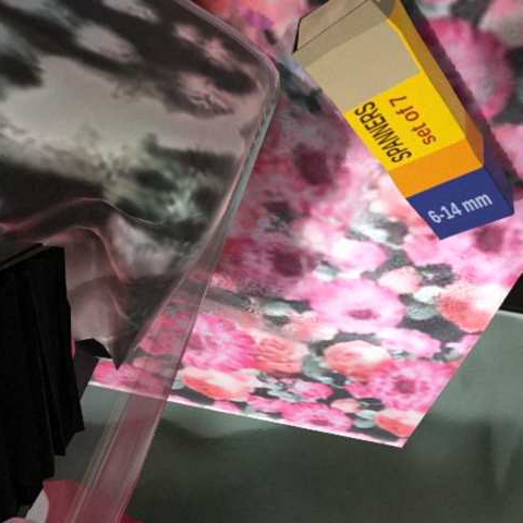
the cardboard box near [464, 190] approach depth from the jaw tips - 160 mm
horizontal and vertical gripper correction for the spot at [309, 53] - 5 mm to the left; 47 mm up
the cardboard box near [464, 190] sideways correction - 57 mm to the right
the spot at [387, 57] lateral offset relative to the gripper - 22 mm to the right
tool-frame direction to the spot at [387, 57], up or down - up
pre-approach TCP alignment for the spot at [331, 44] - 2 mm to the right; 50 mm up
